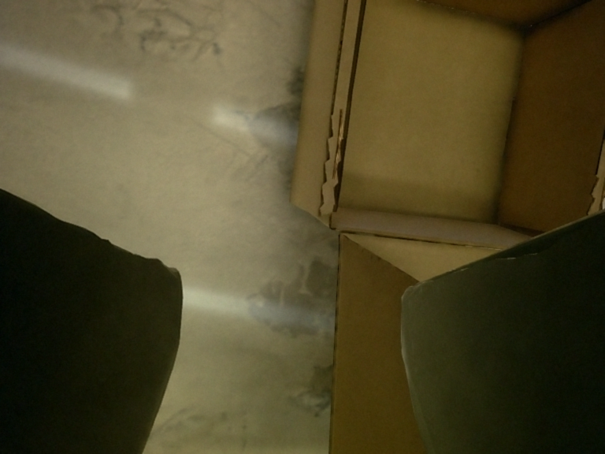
Measured from the camera, pixel (554, 1) is 19.4 cm away.
From the look of it, pixel (427, 325) is 6.1 cm from the camera.
From the lens, pixel (72, 8) is about 18.5 cm away.
Looking at pixel (327, 46) and pixel (307, 4), what sits nearer the lens is pixel (327, 46).
